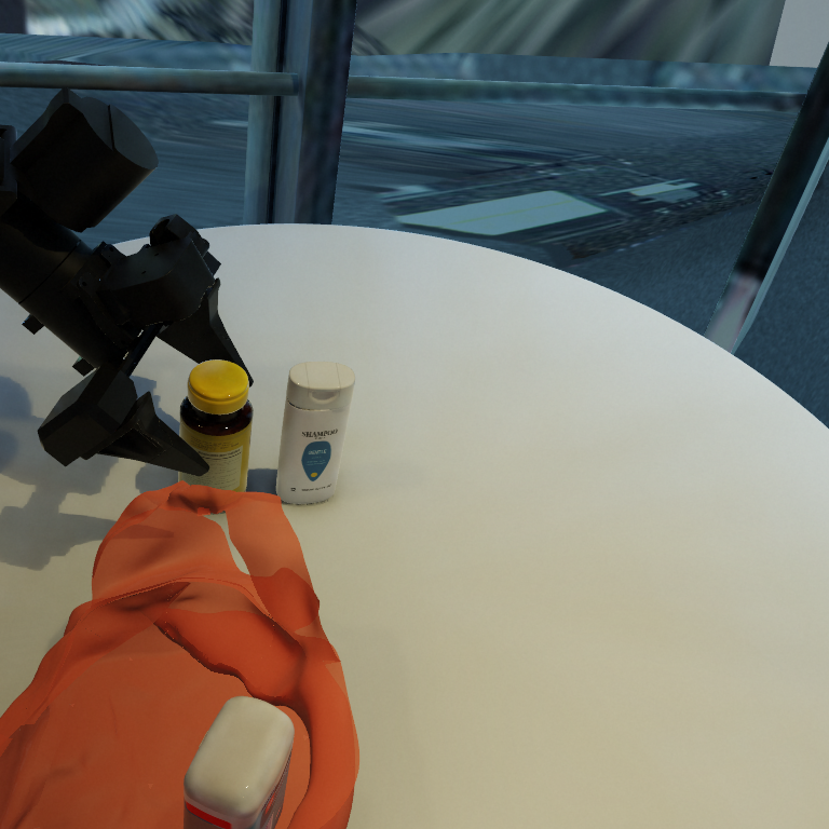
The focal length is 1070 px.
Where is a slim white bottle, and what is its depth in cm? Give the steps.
Position in the image: (315, 479)
Edges: (279, 448), (342, 456)
Apparent size = √((342 - 279)² + (456 - 448)²) = 64 px
Physical size ≈ 4.6 cm
Distance from the camera = focal length · physical size / apparent size = 1070 · 4.6 / 64 = 76.9 cm
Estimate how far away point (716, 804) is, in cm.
67.6
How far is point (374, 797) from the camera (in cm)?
63.8
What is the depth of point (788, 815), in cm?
68.0
